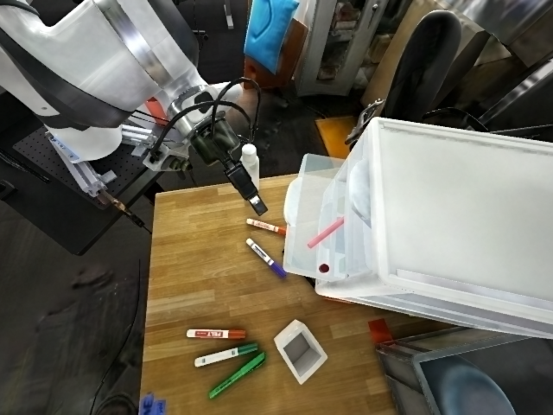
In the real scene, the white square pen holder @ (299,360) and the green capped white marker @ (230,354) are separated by 6 in, point to point.
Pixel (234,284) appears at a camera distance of 19 in.
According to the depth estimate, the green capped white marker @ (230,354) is 16 in from the camera.
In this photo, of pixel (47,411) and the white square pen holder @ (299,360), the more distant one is pixel (47,411).
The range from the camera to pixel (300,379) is 14 in.
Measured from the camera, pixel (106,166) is 23 in away.
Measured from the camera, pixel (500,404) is 14 in away.
